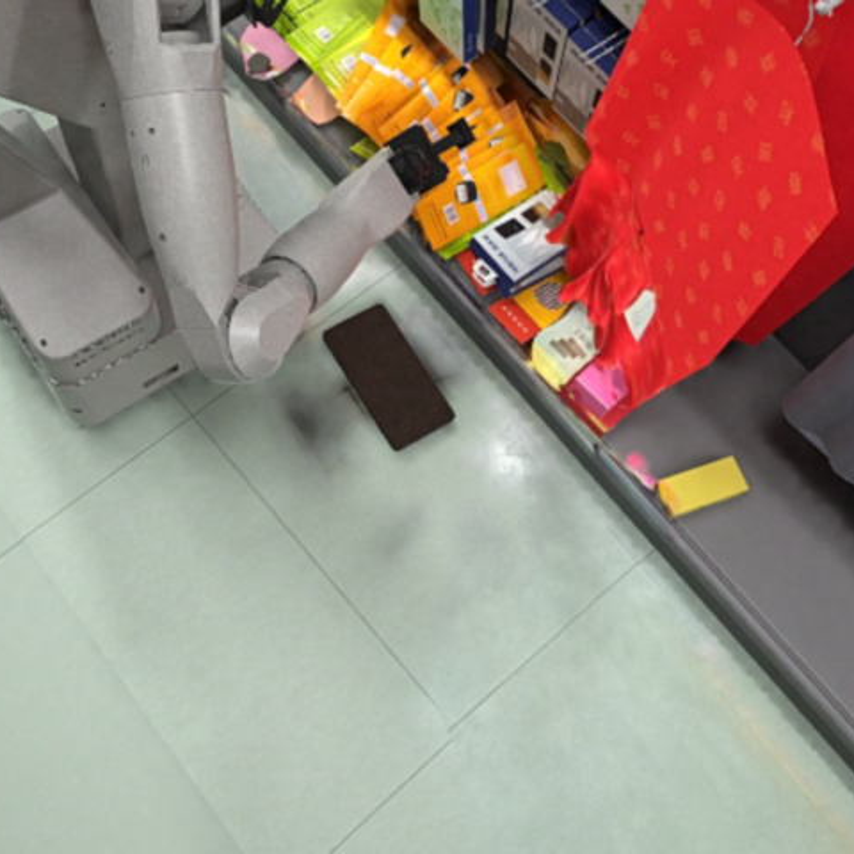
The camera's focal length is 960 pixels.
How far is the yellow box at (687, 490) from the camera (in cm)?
182.2
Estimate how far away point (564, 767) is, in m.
1.762
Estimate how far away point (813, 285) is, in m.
1.464
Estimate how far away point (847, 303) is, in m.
1.738
